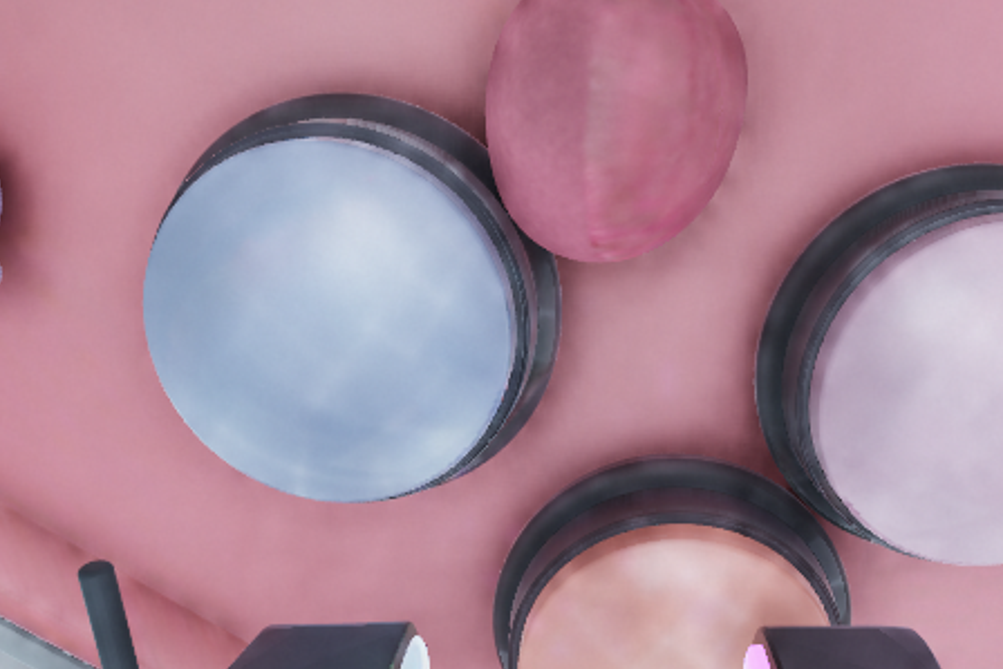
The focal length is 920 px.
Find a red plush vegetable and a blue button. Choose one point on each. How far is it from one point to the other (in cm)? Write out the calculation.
Red plush vegetable: at (605, 166), depth ≈ 15.8 cm
Blue button: at (350, 365), depth ≈ 17.4 cm
Difference across the image ≈ 5.8 cm
Depth difference = 17.4 − 15.8 = 1.6 cm
Total distance = √(difference across the image² + depth difference²) = √(5.8² + 1.6²) = 6.0 cm
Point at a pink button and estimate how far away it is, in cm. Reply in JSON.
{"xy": [979, 406], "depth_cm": 17.5}
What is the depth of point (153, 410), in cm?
22.2
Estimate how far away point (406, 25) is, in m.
0.192
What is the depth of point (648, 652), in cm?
19.5
